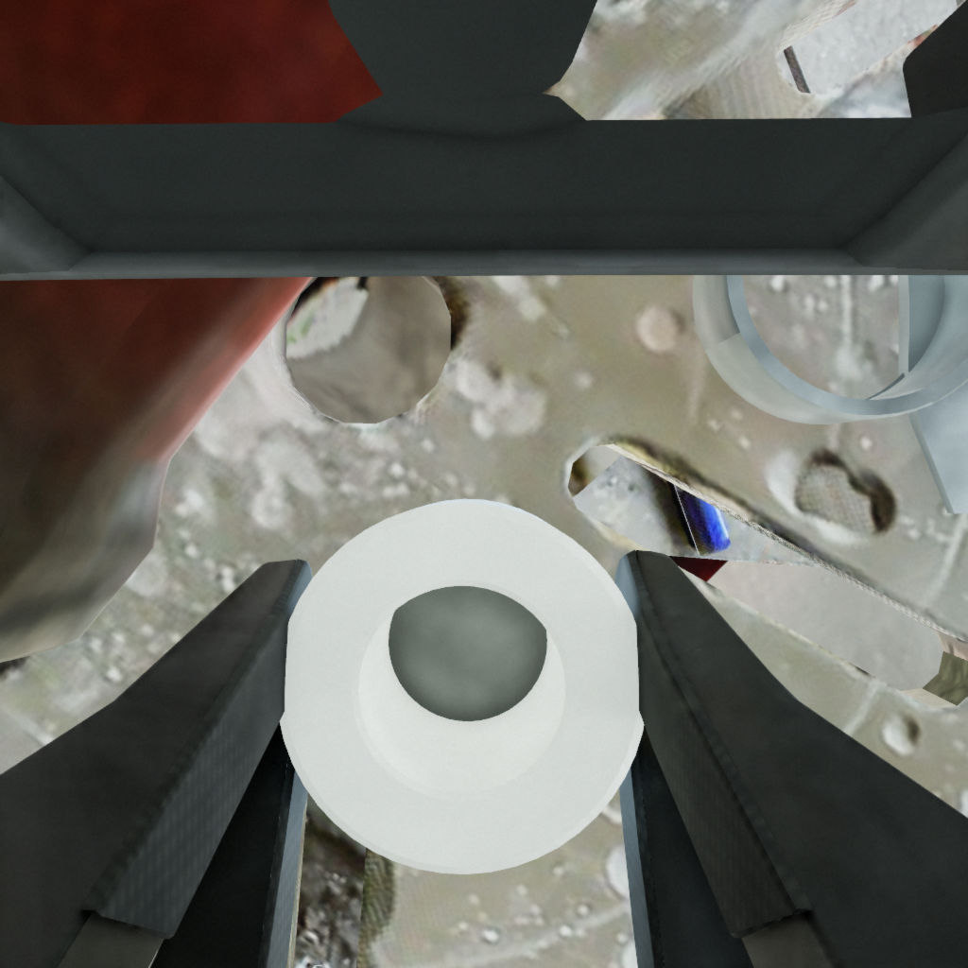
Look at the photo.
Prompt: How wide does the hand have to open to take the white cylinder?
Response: 3.3 centimetres.

